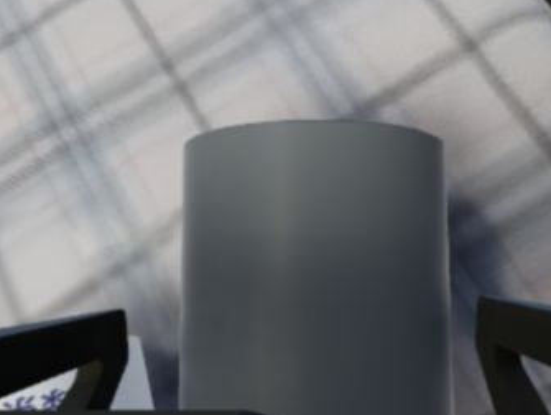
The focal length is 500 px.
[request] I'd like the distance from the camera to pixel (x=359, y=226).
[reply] Depth: 105 millimetres.
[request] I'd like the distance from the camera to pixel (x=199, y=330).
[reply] Depth: 116 millimetres.
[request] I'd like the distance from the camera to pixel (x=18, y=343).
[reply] Depth: 92 millimetres.
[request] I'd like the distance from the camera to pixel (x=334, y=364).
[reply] Depth: 102 millimetres.
